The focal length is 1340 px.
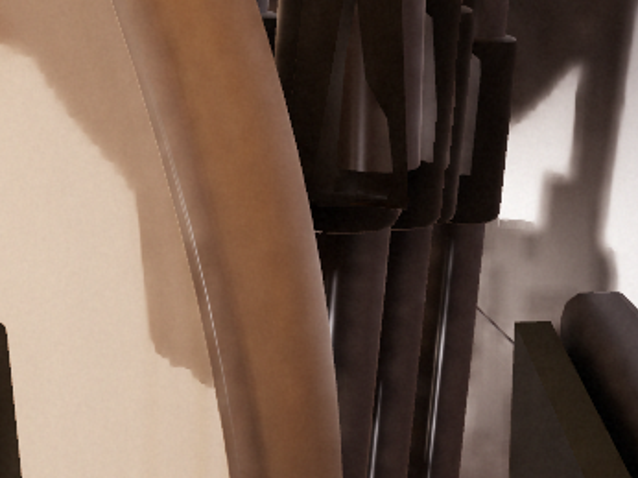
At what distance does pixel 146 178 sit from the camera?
0.10 meters

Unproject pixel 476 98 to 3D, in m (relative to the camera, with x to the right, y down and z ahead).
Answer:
(0.017, -0.015, 0.144)

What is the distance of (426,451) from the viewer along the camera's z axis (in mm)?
158

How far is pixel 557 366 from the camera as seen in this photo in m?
0.07

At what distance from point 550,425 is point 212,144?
21 mm

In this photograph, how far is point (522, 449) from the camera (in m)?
0.07

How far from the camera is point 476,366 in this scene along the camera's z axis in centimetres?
29.7

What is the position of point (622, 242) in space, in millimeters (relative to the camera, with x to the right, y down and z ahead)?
(63, 1, 278)

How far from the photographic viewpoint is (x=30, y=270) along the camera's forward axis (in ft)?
0.38

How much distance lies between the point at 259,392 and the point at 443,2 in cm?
5.5

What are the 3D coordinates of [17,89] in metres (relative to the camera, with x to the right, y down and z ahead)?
(-0.024, -0.012, 0.108)

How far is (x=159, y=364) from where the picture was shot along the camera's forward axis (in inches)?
4.16

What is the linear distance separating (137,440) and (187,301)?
0.02 metres

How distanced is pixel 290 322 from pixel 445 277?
0.08 meters

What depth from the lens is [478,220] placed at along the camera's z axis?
14.9 centimetres

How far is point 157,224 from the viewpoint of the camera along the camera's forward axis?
10.0cm
